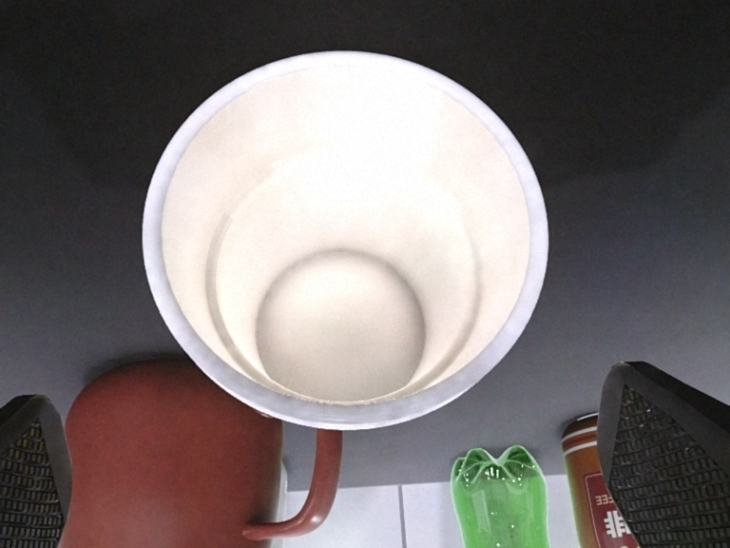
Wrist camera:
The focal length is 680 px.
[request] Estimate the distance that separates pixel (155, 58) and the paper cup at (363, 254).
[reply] 8.9 centimeters.
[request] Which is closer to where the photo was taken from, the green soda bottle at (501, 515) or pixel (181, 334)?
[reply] Pixel (181, 334).
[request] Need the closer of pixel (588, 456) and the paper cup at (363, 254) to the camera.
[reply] The paper cup at (363, 254).
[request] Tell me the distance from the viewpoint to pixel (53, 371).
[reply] 28.9 centimeters.
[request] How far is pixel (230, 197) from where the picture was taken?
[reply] 15.4 centimeters.
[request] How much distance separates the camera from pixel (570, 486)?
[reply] 38.7 centimeters.
